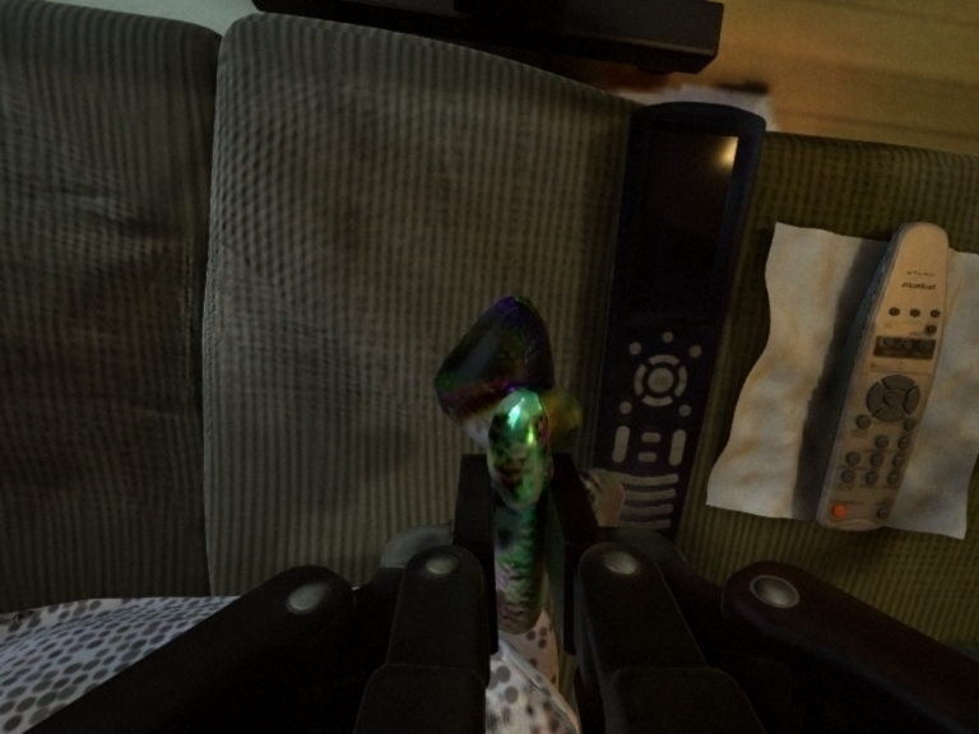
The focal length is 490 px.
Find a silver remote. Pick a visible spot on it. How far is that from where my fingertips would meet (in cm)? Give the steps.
Where the fingertips would meet: at (517, 489), depth ≈ 11.7 cm
Silver remote: at (882, 402), depth ≈ 26.2 cm
Forward = object depth - fingertip depth = 26.2 - 11.7 = 14.5 cm
Right of the fingertips ≈ 20.2 cm
Down from the fingertips ≈ -1.0 cm
Total distance = √(forward² + right² + down²) = √(14.5² + 20.2² + (-1.0)²) = 24.9 cm
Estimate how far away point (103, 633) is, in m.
0.214
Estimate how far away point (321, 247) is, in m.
0.245
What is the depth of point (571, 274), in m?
0.257
